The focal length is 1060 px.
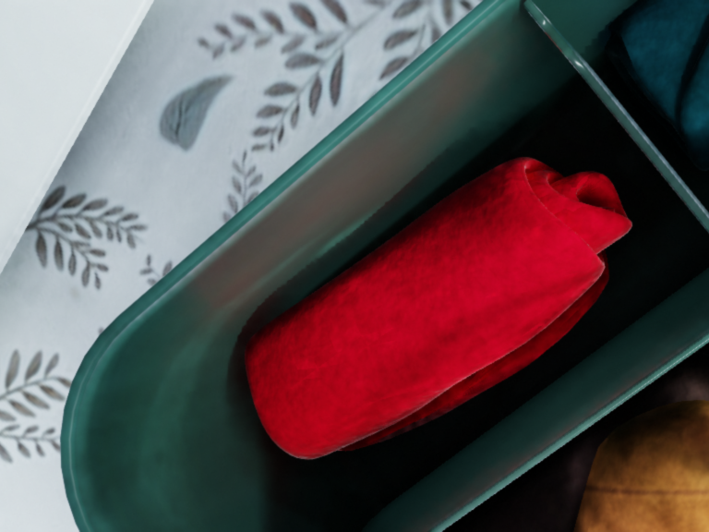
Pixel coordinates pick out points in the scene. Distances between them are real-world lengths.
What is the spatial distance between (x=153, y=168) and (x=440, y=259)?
96 millimetres

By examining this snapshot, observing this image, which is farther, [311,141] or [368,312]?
[311,141]

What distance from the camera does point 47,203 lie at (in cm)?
28.0

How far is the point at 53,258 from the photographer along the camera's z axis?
28.1 cm

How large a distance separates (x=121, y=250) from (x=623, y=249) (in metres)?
0.126

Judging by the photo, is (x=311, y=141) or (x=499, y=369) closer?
(x=499, y=369)

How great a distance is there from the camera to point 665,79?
0.675ft

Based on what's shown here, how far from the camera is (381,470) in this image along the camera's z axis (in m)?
0.263

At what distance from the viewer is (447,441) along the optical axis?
25.8 cm

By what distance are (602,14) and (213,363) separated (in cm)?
10.8

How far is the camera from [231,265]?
0.194 m

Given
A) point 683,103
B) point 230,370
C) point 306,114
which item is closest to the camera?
point 683,103

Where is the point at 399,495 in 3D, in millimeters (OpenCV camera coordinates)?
(11, 57, 263)

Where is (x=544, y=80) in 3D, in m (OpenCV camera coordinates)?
(0.040, -0.039, 0.222)

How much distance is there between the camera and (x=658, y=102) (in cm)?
20.7

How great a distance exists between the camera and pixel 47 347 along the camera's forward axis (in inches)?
11.23

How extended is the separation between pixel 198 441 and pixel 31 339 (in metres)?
0.081
